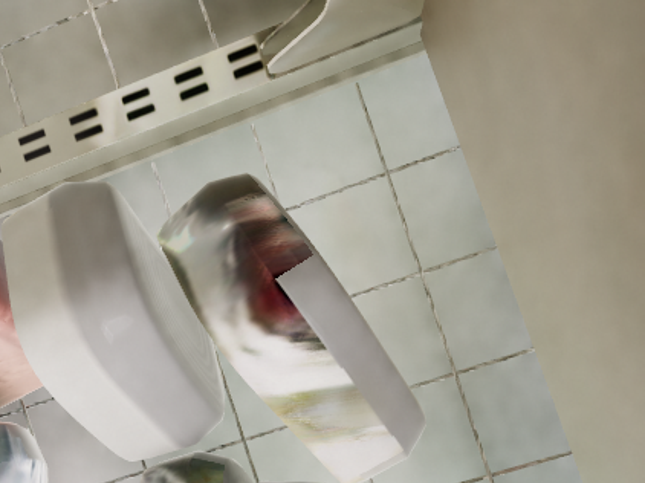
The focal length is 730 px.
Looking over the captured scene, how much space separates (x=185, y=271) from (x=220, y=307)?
0.025 metres

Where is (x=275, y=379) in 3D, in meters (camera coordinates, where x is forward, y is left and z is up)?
(0.253, 0.016, -0.048)

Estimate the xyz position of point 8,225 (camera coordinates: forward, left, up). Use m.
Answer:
(0.274, 0.121, 0.006)

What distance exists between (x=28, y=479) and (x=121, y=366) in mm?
71

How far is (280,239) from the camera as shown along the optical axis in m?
0.253

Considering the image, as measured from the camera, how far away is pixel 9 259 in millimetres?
261

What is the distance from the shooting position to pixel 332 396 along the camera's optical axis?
26.7 centimetres

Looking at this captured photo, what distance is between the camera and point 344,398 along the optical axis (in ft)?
0.884

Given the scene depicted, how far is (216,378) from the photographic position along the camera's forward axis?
34.3 centimetres

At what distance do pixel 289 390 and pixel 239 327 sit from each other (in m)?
0.032

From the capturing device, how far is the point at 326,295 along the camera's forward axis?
25.0 cm

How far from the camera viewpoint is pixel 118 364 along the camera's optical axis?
0.254 metres

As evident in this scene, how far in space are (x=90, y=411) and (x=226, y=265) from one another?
0.083m

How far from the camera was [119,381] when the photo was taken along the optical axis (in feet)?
0.858

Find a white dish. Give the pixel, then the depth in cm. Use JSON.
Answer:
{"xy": [89, 309], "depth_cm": 24.2}

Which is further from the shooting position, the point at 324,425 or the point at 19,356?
the point at 19,356
